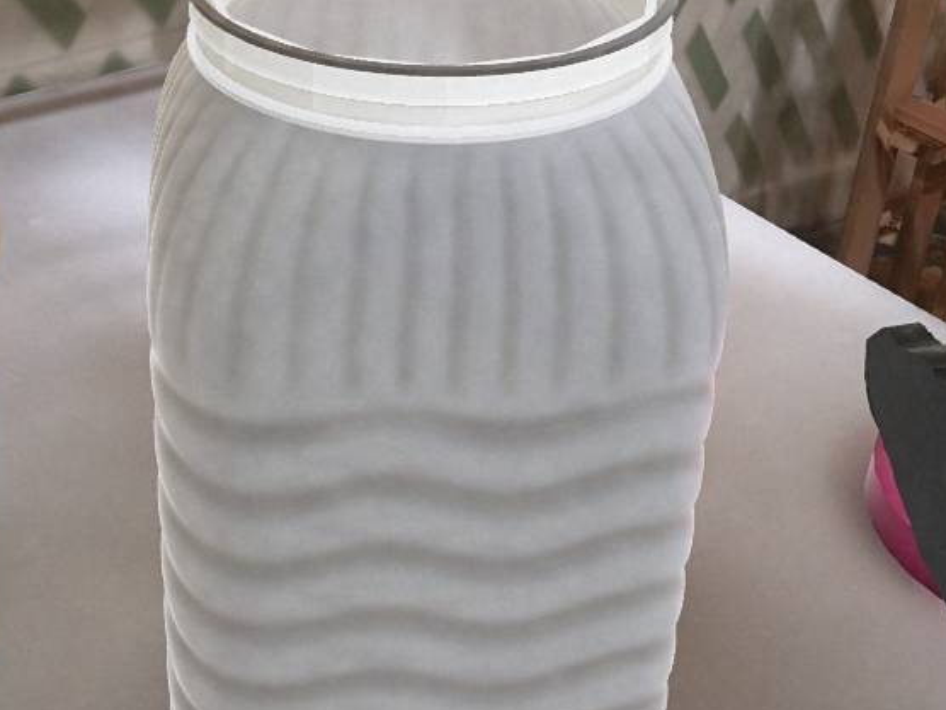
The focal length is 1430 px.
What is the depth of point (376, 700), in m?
0.266
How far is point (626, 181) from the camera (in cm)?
22.6
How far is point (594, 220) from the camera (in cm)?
22.4
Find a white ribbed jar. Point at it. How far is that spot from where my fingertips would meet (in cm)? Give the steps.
Where the fingertips would meet: pixel (301, 299), depth ≈ 14.6 cm
White ribbed jar: pixel (489, 515), depth ≈ 24.6 cm
Forward = object depth - fingertip depth = 24.6 - 14.6 = 10.0 cm
Right of the fingertips ≈ 3.3 cm
Down from the fingertips ≈ 4.2 cm
Straight-line distance = √(forward² + right² + down²) = √(10.0² + 3.3² + 4.2²) = 11.3 cm
